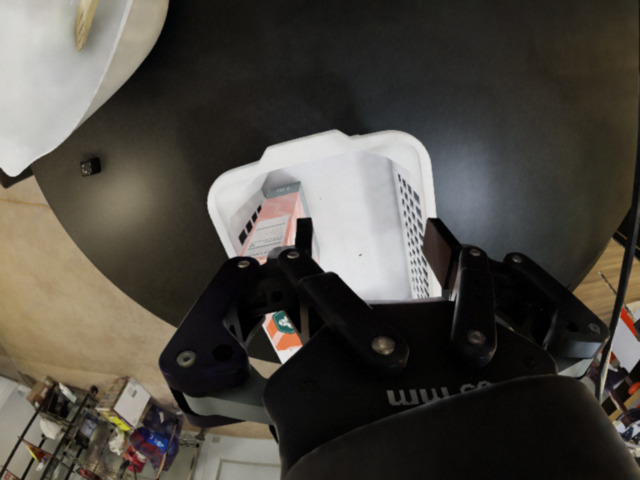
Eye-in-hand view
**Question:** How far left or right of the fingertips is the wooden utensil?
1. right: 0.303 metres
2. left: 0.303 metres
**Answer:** 2

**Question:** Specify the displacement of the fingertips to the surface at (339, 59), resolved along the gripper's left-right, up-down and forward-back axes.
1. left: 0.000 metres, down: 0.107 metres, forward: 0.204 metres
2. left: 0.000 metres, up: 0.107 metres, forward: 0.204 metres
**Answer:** 2

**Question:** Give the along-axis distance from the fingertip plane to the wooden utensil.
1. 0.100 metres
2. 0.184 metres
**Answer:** 2

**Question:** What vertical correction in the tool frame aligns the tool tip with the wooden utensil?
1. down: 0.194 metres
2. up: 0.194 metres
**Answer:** 2

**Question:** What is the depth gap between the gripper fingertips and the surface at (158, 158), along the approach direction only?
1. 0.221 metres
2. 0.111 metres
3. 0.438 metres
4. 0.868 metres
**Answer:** 1

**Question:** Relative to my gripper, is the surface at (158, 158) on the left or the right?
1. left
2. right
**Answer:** 1

